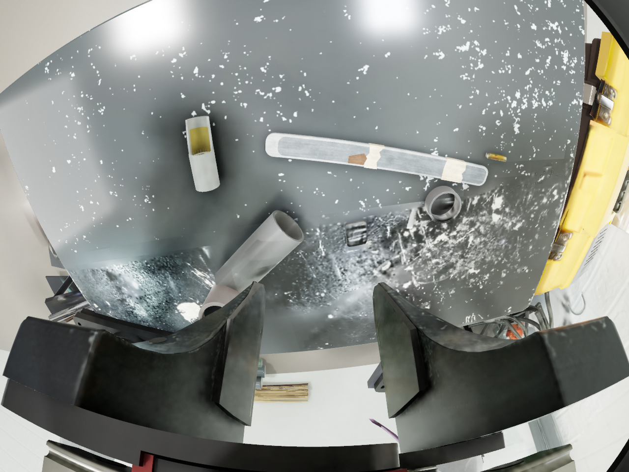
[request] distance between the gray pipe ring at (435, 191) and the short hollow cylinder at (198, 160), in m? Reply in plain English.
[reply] Straight-line distance, the gray pipe ring at (435, 191) to the short hollow cylinder at (198, 160): 0.201 m.
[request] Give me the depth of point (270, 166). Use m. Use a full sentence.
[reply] The range from the camera to point (270, 166) is 0.247 m.
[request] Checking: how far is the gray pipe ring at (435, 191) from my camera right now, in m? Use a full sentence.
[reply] Judging by eye, the gray pipe ring at (435, 191) is 0.256 m from the camera.
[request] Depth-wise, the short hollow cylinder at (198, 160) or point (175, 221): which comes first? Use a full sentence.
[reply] Between point (175, 221) and the short hollow cylinder at (198, 160), the nearer to the camera turns out to be the short hollow cylinder at (198, 160).
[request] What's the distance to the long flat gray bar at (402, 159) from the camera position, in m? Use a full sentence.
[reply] The long flat gray bar at (402, 159) is at a depth of 0.239 m.
